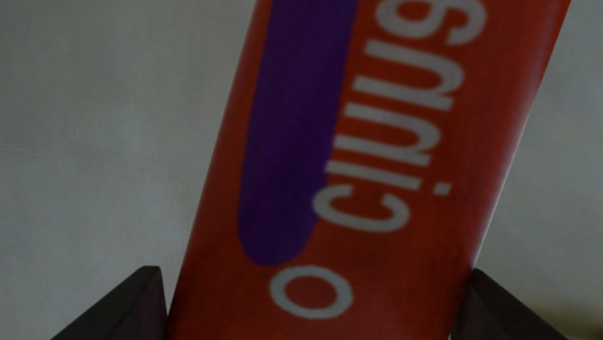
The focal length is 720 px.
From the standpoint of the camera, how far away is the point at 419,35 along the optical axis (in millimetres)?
80

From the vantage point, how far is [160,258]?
20.0 centimetres

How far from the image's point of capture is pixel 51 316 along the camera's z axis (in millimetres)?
168

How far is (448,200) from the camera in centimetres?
9.5

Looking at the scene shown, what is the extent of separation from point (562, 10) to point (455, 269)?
0.124 ft

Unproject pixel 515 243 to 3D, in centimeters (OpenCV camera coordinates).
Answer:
(8.2, 2.8, 27.8)

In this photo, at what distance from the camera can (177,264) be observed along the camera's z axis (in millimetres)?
207

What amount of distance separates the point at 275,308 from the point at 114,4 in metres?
0.097

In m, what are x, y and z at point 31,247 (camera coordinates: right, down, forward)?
(-0.060, 0.017, 0.159)

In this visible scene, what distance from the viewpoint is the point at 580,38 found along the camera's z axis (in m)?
0.217

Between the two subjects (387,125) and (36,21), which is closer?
(387,125)

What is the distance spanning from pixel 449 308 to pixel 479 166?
25mm

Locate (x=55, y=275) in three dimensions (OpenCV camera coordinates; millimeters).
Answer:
(-57, 25, 167)

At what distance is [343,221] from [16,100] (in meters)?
0.087

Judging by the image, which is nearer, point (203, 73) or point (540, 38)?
point (540, 38)

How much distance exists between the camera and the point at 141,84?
0.182 meters

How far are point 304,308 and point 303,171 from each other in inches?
0.91

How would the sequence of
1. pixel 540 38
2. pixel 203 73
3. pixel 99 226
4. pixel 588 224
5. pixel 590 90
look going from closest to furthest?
pixel 540 38 < pixel 99 226 < pixel 203 73 < pixel 590 90 < pixel 588 224

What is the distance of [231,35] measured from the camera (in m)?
0.213

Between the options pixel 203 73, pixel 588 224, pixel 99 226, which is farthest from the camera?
pixel 588 224

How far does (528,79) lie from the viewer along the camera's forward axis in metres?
0.087

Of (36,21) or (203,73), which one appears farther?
(203,73)

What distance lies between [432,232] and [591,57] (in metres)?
0.146
